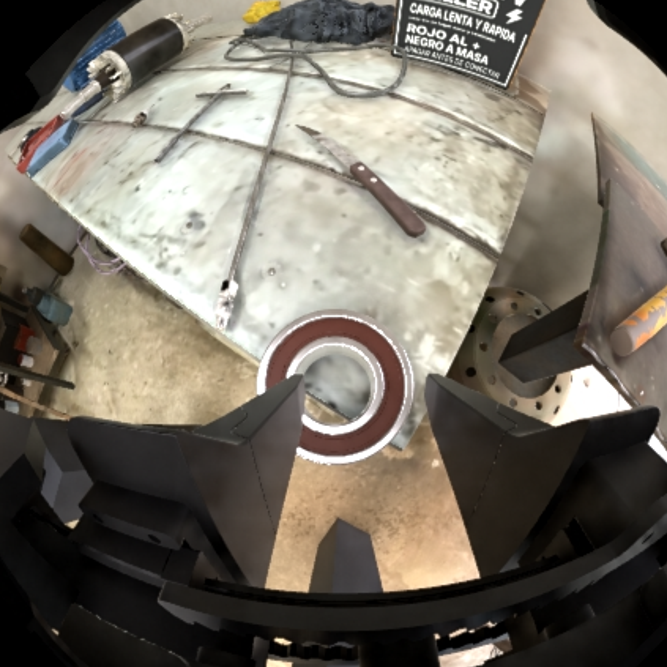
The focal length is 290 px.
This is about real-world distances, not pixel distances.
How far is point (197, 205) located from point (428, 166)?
242 millimetres

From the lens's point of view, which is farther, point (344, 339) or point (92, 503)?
point (344, 339)

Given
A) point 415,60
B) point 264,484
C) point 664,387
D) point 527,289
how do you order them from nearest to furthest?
point 264,484 < point 664,387 < point 415,60 < point 527,289

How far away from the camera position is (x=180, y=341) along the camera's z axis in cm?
112.8

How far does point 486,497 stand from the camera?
5.8cm

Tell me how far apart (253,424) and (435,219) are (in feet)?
0.822

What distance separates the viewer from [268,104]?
31.4 centimetres

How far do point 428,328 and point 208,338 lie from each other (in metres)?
1.078

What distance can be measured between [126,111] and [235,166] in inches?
16.29

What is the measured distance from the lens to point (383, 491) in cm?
93.8

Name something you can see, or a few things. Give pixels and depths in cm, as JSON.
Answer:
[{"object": "silver ball bearing", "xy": [309, 331], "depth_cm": 19.2}, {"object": "small knife", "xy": [417, 226], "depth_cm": 23.0}, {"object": "dark rag", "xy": [349, 22], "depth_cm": 35.5}, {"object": "long thin metal rod", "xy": [227, 287], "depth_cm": 21.9}, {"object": "yellow handled hammer", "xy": [647, 317], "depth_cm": 12.5}]

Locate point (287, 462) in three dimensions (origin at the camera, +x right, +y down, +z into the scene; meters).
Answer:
(-0.014, 0.038, 0.082)

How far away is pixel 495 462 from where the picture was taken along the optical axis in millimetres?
57

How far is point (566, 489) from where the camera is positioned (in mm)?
36

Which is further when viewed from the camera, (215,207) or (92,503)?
(215,207)

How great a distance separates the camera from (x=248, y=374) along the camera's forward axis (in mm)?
1078

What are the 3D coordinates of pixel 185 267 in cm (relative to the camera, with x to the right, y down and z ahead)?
(-13.5, -6.1, 24.1)

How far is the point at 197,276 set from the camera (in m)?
0.237
